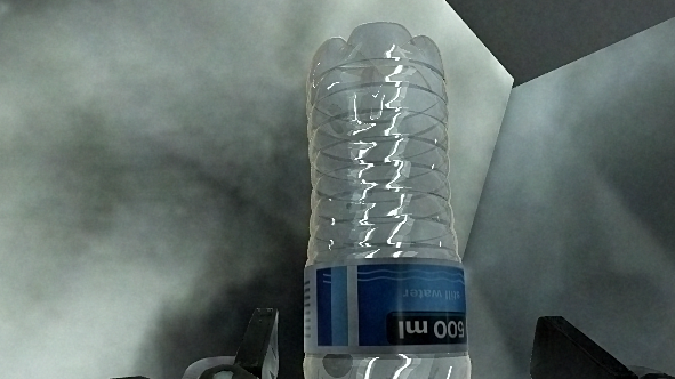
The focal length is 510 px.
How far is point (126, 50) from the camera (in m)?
0.20
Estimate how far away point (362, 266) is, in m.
0.18
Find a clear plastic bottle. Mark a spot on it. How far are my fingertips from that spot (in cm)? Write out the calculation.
Where the fingertips would meet: pixel (399, 322), depth ≈ 17.2 cm
Clear plastic bottle: pixel (398, 112), depth ≈ 19.3 cm
Forward = object depth - fingertip depth = 19.3 - 17.2 = 2.1 cm
Right of the fingertips ≈ 0.2 cm
Down from the fingertips ≈ -7.6 cm
Total distance = √(forward² + right² + down²) = √(2.1² + 0.2² + (-7.6)²) = 7.9 cm
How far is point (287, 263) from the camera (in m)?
0.22
